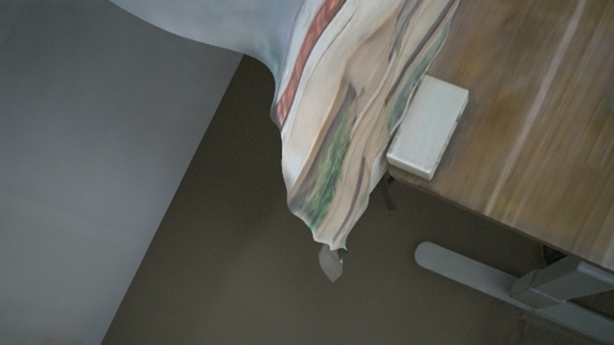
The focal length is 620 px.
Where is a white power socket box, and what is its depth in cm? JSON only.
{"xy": [437, 119], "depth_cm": 91.3}
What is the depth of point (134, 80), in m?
1.562
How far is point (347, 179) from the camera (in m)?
0.705
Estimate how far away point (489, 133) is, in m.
0.941
